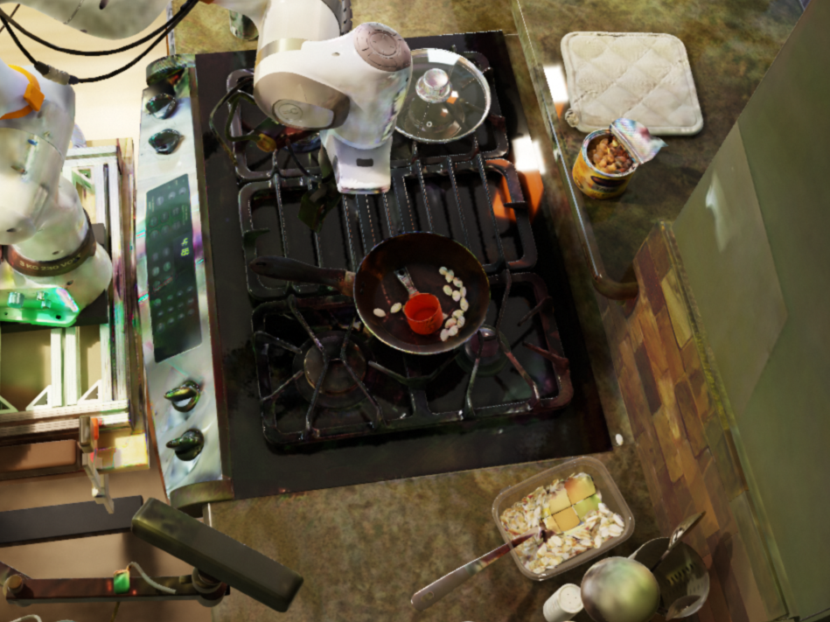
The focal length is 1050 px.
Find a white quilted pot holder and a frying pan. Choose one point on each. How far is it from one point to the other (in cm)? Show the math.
White quilted pot holder: at (608, 71), depth ≈ 163.6 cm
Frying pan: at (432, 251), depth ≈ 158.7 cm
Difference in the image plane ≈ 39.6 cm
Depth difference = 163.6 - 158.7 = 4.9 cm
Distance = sqrt(difference in the image plane^2 + depth difference^2) = sqrt(39.6^2 + 4.9^2) = 39.9 cm
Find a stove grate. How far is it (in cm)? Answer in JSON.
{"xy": [536, 404], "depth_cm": 151.0}
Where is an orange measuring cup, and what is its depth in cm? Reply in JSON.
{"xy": [428, 311], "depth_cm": 154.3}
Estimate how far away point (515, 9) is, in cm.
171.3
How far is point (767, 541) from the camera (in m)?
1.19
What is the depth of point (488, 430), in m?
1.53
